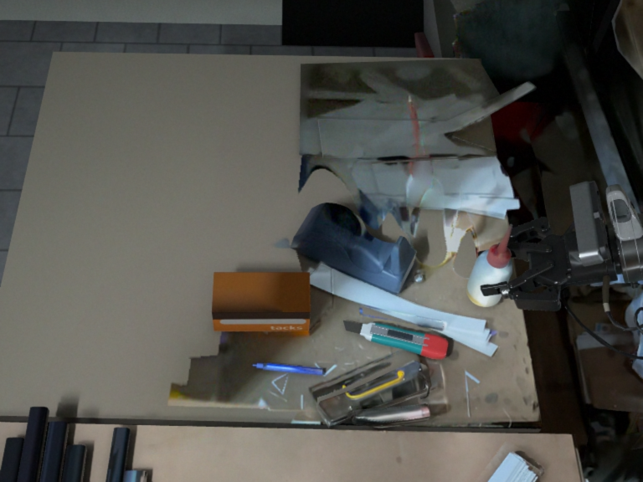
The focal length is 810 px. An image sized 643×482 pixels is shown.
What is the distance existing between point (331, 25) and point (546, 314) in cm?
123.8

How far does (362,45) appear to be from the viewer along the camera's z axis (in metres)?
2.645

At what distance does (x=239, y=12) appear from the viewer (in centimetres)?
264.5

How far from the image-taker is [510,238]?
3.802 ft

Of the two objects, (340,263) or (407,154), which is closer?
(340,263)

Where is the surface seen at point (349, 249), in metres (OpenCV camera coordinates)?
(0.041, 0.013, 1.181)

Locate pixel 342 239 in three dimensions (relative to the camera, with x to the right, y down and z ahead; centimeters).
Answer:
(3.0, -0.2, 117.2)

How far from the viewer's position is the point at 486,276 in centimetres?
112.2

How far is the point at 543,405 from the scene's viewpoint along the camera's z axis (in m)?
1.727

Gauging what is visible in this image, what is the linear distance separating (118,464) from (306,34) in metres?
1.880

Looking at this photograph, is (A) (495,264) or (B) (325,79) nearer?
(A) (495,264)

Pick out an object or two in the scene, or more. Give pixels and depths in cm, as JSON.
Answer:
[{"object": "dark blue tape dispenser", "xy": [336, 240], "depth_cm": 116.7}, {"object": "white strips", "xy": [470, 332], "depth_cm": 116.9}, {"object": "glue bottle", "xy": [485, 270], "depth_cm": 112.1}, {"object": "long dark bar", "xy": [120, 441], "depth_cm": 99.4}, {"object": "grey sheets", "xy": [339, 87], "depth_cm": 142.8}]

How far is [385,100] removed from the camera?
55.71 inches

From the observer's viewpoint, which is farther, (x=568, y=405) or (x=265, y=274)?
(x=568, y=405)

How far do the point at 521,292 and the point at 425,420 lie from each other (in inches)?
8.48

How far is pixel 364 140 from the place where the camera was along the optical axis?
1353 mm

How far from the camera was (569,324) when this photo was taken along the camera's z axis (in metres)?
1.789

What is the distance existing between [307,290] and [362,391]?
160mm
